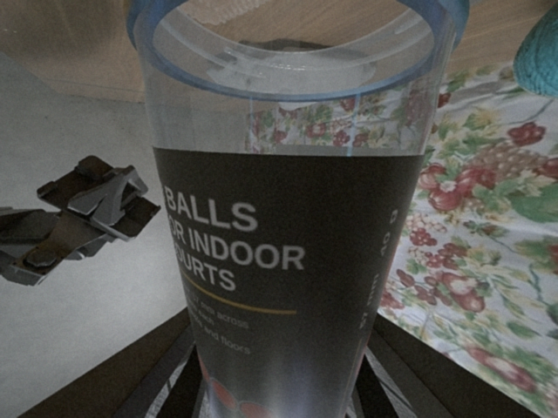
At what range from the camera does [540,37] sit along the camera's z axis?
0.545 ft

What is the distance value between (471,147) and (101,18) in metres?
0.70

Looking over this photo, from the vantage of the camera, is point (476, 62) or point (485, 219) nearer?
point (476, 62)

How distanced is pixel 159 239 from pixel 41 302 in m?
0.47

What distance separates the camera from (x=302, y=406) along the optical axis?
0.04 m

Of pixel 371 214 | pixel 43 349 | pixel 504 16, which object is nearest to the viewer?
pixel 371 214

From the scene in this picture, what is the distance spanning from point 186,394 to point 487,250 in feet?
2.09

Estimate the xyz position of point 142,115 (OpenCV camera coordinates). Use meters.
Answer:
(-0.599, -0.412, 0.781)

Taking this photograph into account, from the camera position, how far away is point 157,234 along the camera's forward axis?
3.134 ft

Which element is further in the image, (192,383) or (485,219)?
(485,219)

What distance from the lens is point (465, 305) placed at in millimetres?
476

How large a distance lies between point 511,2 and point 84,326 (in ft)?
5.20

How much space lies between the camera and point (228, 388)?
0.142ft

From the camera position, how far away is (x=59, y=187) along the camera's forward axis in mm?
208

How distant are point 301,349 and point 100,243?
37.4cm

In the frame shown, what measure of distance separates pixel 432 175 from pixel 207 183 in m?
0.60

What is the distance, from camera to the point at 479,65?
360mm

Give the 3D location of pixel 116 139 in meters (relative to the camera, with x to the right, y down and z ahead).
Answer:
(-0.686, -0.292, 0.750)

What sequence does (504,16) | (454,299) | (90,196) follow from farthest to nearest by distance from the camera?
(454,299), (504,16), (90,196)

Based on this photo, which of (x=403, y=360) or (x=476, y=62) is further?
(x=476, y=62)

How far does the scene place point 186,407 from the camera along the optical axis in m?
0.07

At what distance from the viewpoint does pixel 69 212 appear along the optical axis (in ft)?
0.68

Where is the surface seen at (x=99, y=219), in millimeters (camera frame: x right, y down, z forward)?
(-205, 11, 204)
